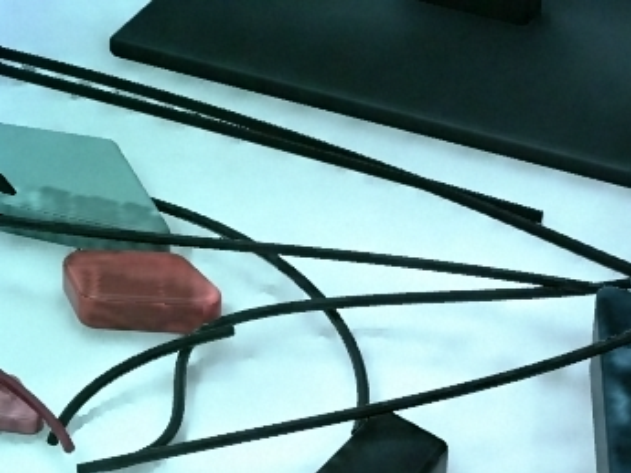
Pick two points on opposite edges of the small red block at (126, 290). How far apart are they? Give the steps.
Physical span ~ 5.7 cm
Endpoints: (62, 288), (221, 295)
Span in pixels = sqrt((221 - 62)**2 + (295 - 288)**2) = 159 px
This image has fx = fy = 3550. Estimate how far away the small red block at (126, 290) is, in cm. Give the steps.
Depth = focal length * physical span / span in pixels = 3550 * 5.7 / 159 = 127.3 cm
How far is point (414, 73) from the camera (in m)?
1.355
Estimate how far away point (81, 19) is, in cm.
139.3
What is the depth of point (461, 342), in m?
1.219
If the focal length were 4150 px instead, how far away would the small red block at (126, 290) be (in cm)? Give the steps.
Depth = focal length * physical span / span in pixels = 4150 * 5.7 / 159 = 148.8 cm
